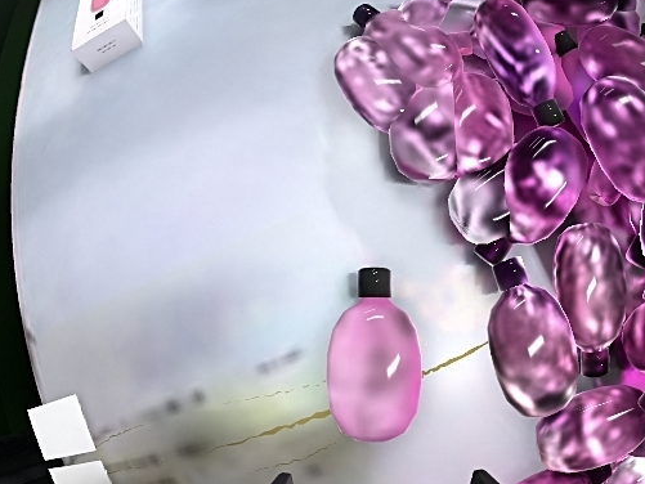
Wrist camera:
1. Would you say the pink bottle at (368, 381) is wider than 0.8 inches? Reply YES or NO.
YES
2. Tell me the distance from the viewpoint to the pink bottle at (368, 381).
roughly 5.4 inches
